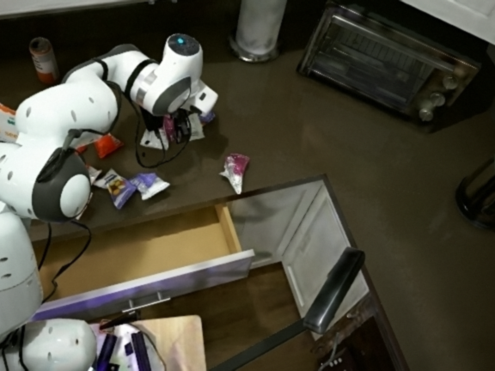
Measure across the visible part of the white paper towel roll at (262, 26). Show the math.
Actual size ≈ 12.6 cm
Opposite edges: (238, 23), (279, 29)
Apparent size = √((279 − 238)² + (29 − 23)²) = 41 px
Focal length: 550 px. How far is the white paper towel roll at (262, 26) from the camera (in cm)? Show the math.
Distance = focal length × actual size / apparent size = 550 × 12.6 / 41 = 169.0 cm
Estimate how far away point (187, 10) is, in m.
1.713
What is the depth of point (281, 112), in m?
1.663
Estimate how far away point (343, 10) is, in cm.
151.2
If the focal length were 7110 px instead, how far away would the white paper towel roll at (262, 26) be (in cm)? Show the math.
Distance = focal length × actual size / apparent size = 7110 × 12.6 / 41 = 2185.0 cm
